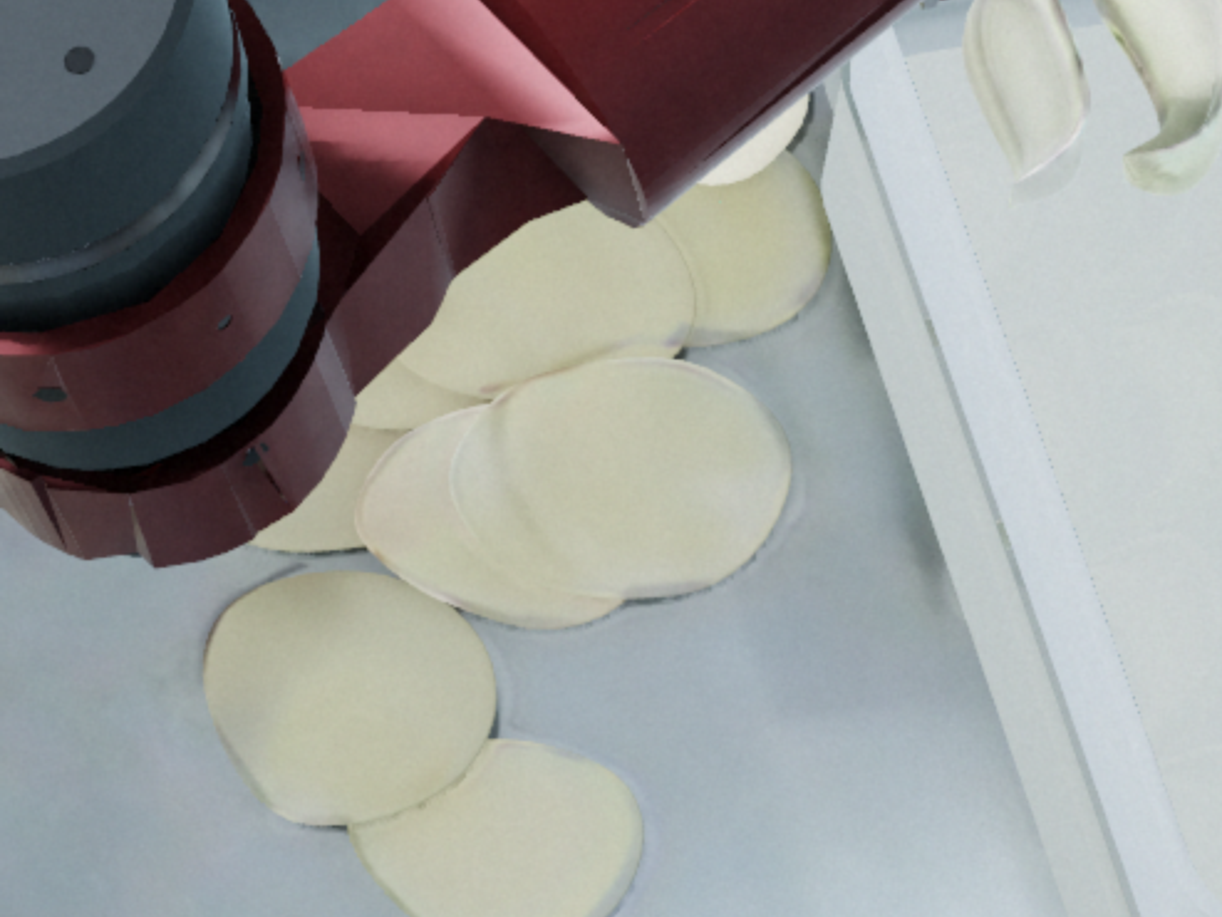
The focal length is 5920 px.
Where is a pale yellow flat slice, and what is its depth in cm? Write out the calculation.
Location: (573, 819)
Endpoints: (409, 916), (623, 783)
Size in pixels = sqrt((623 - 409)^2 + (916 - 783)^2) = 252 px
Actual size ≈ 5.8 cm
Depth = focal length * actual size / size in pixels = 5920 * 5.8 / 252 = 136.3 cm
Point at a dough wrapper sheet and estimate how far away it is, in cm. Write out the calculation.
Location: (442, 546)
Endpoints: (400, 438), (533, 629)
Size in pixels = sqrt((533 - 400)^2 + (629 - 438)^2) = 233 px
Actual size ≈ 5.6 cm
Depth = focal length * actual size / size in pixels = 5920 * 5.6 / 233 = 142.3 cm
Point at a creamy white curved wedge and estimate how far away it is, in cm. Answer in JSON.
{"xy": [1024, 38], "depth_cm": 136.4}
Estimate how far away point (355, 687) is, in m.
1.316
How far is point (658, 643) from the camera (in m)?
1.337
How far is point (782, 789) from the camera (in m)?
1.321
